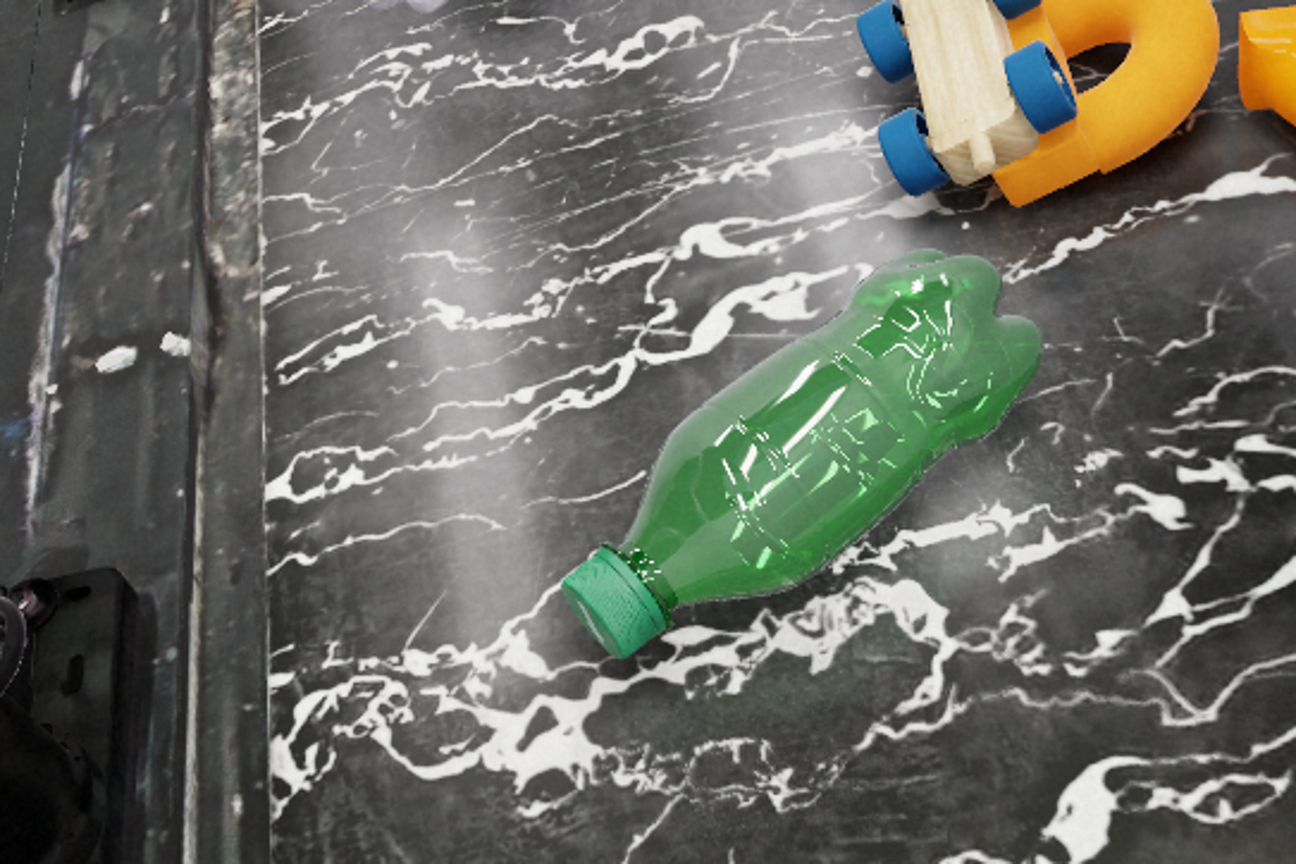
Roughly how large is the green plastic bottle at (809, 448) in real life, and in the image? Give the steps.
True size ≈ 14.0 cm
Edge pixels: (632, 590), (999, 297)
Size in pixels = sqrt((999 - 632)^2 + (590 - 297)^2) = 470 px
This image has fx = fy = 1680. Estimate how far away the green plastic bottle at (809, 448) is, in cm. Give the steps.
Distance = focal length * true size / size in pixels = 1680 * 14.0 / 470 = 50.0 cm
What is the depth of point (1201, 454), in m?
0.506
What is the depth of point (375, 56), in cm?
77.2
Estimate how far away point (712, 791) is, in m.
0.485
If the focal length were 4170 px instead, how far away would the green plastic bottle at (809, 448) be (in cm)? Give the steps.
Distance = focal length * true size / size in pixels = 4170 * 14.0 / 470 = 124.2 cm
